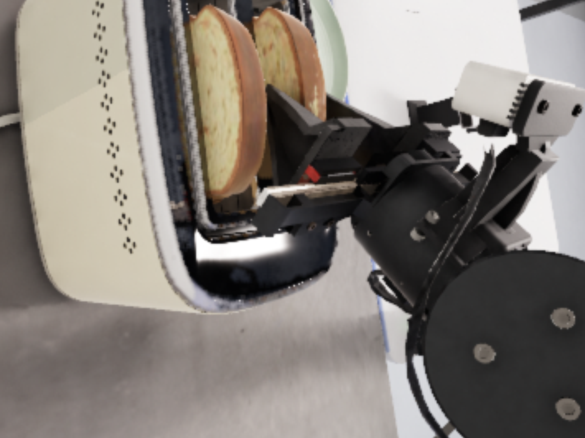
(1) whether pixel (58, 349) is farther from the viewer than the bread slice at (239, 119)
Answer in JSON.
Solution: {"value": true}
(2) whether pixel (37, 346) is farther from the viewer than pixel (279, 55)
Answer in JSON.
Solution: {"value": true}
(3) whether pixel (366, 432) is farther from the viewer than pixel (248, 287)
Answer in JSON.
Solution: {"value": true}
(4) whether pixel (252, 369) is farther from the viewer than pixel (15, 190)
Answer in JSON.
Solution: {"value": true}
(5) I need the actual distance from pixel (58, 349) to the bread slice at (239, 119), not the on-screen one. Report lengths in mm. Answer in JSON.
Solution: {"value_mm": 252}
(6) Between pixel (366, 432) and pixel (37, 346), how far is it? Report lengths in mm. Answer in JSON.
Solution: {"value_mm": 442}
